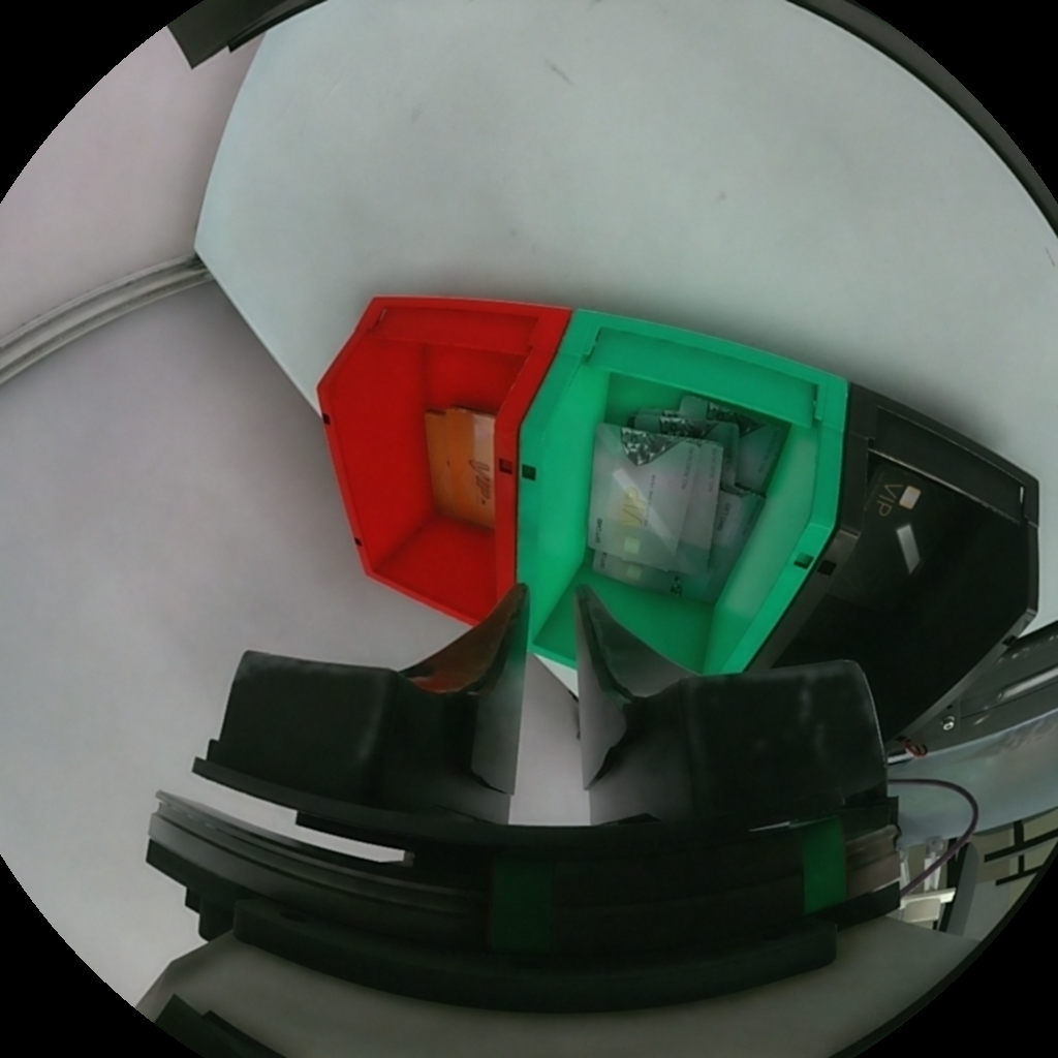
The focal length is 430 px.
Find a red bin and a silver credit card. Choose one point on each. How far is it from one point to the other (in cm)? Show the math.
Red bin: at (383, 422), depth ~ 24.3 cm
Silver credit card: at (635, 487), depth ~ 22.3 cm
Offset across the image ~ 15.1 cm
Depth offset = 24.3 - 22.3 = 2.0 cm
Total distance = sqrt(offset across the image**2 + depth offset**2) = sqrt(15.1**2 + 2.0**2) = 15.2 cm
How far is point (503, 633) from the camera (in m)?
0.098
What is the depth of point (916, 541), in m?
0.161
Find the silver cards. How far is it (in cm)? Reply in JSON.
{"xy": [754, 437], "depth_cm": 18.7}
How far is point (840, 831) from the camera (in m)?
0.022
